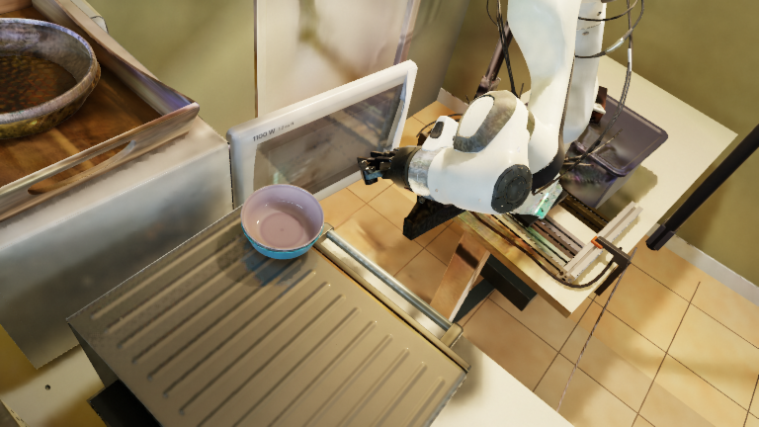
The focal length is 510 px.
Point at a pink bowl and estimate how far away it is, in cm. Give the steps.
Position in the image: (294, 213)
Opposite edges: (241, 217), (323, 217)
Span in the image = 323 - 241 = 82 px
Real span ~ 11.5 cm
Distance from the camera = focal length * real span / span in the image = 510 * 11.5 / 82 = 71.5 cm
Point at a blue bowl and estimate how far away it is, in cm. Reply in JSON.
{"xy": [287, 254], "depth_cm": 69.4}
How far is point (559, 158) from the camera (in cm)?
76.1
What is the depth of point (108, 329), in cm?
61.5
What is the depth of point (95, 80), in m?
0.774
